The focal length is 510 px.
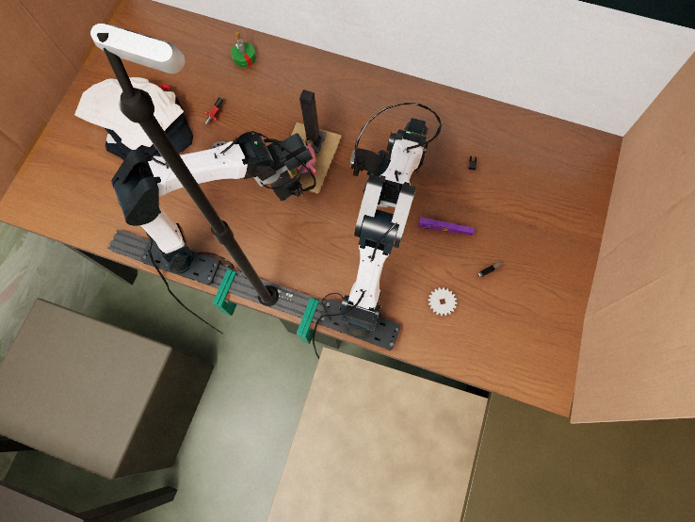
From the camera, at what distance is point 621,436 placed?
123.4 cm

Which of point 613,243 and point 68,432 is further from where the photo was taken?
point 68,432

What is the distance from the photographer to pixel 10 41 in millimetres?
1329

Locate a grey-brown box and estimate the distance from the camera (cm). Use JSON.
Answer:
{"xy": [98, 411], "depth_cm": 149.4}

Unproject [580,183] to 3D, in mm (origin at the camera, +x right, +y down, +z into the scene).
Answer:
(650, -217, 1432)

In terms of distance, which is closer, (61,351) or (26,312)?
(61,351)

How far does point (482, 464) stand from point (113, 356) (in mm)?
1096

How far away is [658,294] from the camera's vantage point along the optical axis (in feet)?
3.15

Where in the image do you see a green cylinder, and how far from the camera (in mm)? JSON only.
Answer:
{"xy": [238, 53], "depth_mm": 1556}

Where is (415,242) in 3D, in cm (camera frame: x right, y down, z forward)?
(18.5, -5.0, 138.6)

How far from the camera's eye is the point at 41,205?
4.723 ft

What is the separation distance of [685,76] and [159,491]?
1.96 meters

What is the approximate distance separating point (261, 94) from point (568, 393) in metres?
1.19

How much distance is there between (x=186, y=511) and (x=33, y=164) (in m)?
1.30

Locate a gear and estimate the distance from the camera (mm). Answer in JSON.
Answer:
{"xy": [450, 306], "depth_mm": 1321}

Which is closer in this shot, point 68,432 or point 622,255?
point 622,255

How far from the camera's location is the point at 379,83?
60.89 inches

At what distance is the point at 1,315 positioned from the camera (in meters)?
1.63

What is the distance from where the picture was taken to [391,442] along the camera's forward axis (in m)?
1.26

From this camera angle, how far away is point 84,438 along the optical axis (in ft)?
4.83

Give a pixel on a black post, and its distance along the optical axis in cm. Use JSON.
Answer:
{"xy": [313, 125], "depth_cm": 137.0}
